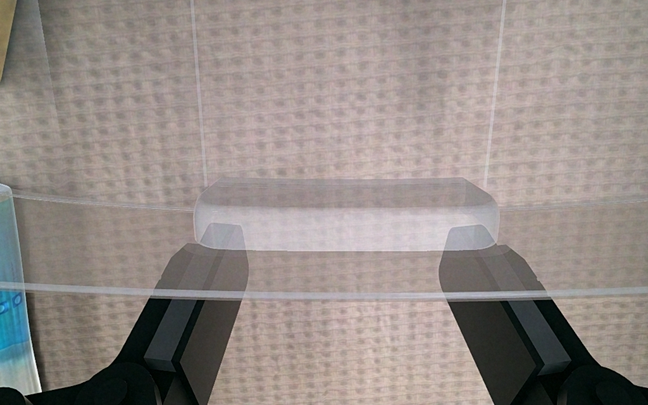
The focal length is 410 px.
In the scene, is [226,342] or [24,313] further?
[24,313]

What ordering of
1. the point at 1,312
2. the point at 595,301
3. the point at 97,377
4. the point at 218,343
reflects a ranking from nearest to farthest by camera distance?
the point at 97,377 < the point at 218,343 < the point at 1,312 < the point at 595,301

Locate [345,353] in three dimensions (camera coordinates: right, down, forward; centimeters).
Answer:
(1.5, 10.2, 27.8)

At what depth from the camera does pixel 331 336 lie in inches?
10.82

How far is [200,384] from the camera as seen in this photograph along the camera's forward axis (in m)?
0.082

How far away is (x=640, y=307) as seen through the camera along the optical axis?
26.7cm

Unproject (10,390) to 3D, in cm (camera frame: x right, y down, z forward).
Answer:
(-5.1, 3.0, 6.6)

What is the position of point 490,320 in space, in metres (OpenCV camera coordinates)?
(0.035, 0.025, 0.085)

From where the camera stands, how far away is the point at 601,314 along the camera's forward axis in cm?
26.9

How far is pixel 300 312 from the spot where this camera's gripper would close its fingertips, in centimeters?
17.6

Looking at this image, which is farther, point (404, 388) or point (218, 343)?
point (404, 388)

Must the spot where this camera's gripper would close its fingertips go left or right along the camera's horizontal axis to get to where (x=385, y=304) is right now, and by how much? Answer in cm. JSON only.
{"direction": "right", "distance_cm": 3.5}

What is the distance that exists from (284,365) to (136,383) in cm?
22.9

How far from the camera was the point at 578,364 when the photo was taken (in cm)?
7.5

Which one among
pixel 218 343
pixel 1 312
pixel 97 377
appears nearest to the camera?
pixel 97 377

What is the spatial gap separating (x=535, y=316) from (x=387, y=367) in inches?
8.79

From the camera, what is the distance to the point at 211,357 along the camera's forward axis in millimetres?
87

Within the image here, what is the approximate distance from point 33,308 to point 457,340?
11.11 inches

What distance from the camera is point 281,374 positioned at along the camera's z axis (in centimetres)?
28.3

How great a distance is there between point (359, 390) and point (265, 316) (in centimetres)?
8.6

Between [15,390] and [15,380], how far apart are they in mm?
238

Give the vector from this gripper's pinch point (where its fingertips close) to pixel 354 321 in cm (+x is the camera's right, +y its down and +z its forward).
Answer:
(1.5, 6.7, 16.6)

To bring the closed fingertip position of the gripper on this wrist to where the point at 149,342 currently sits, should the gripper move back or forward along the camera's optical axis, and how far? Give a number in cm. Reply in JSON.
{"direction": "back", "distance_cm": 2.8}

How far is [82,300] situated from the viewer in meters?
0.268

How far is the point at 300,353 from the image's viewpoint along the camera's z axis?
0.278 meters

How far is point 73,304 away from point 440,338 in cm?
24.5
